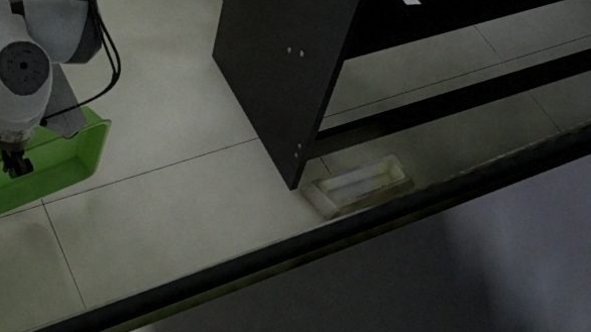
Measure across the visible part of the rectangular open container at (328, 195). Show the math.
Physical span ~ 22.9 cm
Edges: (310, 204), (404, 167)
Span in the image = sqrt((404 - 310)**2 + (204 - 167)**2) = 101 px
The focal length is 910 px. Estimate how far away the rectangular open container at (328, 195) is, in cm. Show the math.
Depth = focal length * physical span / span in the image = 910 * 22.9 / 101 = 206.3 cm
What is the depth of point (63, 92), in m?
1.36
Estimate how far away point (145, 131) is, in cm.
197.4
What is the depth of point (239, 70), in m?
2.01
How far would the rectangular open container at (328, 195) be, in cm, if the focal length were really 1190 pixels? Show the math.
Depth = focal length * physical span / span in the image = 1190 * 22.9 / 101 = 269.8 cm
